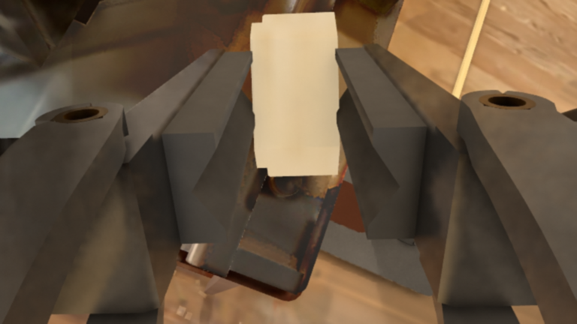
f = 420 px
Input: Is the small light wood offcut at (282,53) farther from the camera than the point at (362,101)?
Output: Yes
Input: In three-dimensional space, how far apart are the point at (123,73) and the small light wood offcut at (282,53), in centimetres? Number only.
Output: 9.7
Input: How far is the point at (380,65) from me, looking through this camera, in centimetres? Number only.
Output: 9.1
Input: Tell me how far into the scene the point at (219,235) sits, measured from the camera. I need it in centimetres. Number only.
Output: 6.7
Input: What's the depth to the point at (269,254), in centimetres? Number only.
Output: 17.8
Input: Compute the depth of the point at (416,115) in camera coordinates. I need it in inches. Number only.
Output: 2.5
